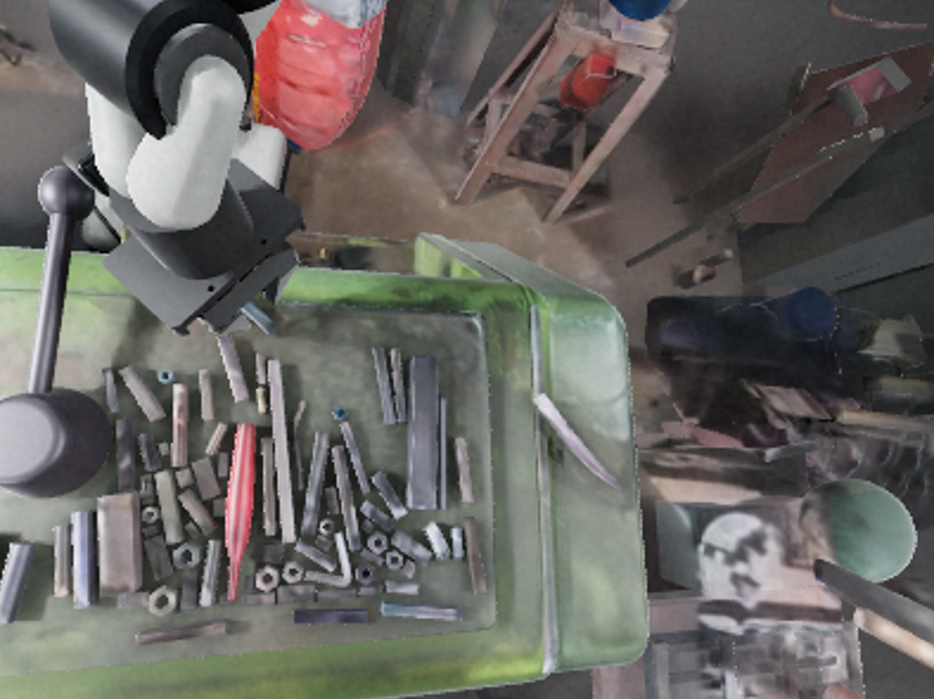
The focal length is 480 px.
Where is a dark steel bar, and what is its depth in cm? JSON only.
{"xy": [423, 420], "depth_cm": 39.2}
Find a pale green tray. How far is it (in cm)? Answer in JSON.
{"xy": [112, 693], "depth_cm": 34.6}
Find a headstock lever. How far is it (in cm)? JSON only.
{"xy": [46, 460], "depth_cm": 30.7}
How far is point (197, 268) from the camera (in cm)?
25.8
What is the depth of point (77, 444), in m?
0.32
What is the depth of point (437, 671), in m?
0.40
